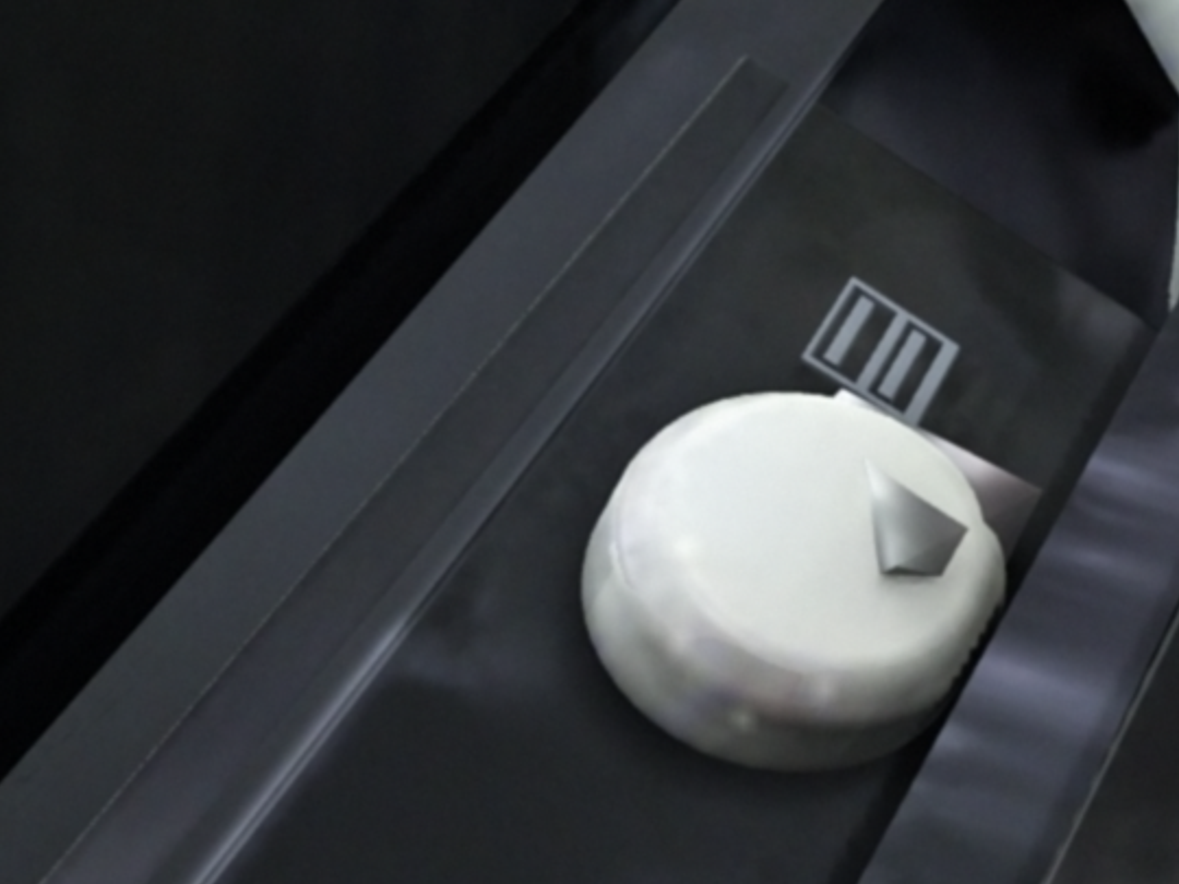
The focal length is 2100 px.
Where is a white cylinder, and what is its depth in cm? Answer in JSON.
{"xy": [745, 601], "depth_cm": 19.4}
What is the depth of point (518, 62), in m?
0.258
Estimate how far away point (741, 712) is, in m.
0.195
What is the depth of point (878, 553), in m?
0.200
